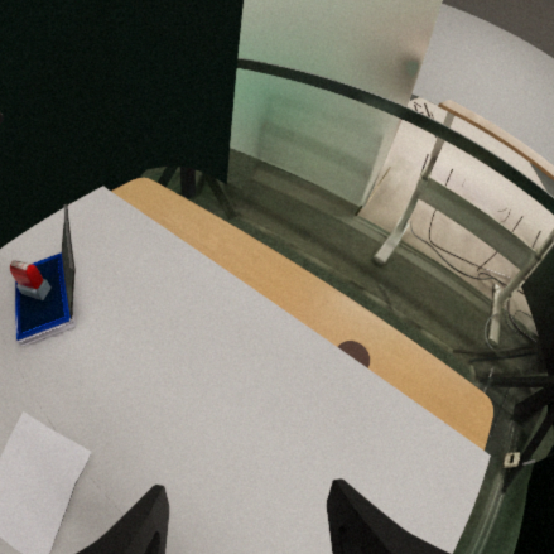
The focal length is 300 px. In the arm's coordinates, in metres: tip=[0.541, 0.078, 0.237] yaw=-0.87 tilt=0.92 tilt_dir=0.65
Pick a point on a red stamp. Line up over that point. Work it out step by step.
Red stamp: pixel (38, 284)
Going straight down, the gripper lands at: (227, 496)
Offset right in the image ≈ -0.255 m
Offset up in the image ≈ 0.215 m
Image right, in the arm's axes = (cos(yaw), sin(yaw)) = (cos(-0.87), sin(-0.87)) = (0.645, -0.764)
Image up, in the arm's axes = (-sin(yaw), cos(yaw)) = (0.764, 0.645)
Move = offset right × image right + offset up × image up = -0.255 × (0.645, -0.764) + 0.215 × (0.764, 0.645) = (0.000, 0.333) m
Target = tip + move = (0.541, 0.078) + (0.000, 0.333) = (0.541, 0.411) m
Length of the move = √(0.000² + 0.333²) = 0.333 m
Already lined up (within 0.02 m)? 0.333 ≥ 0.02, so no
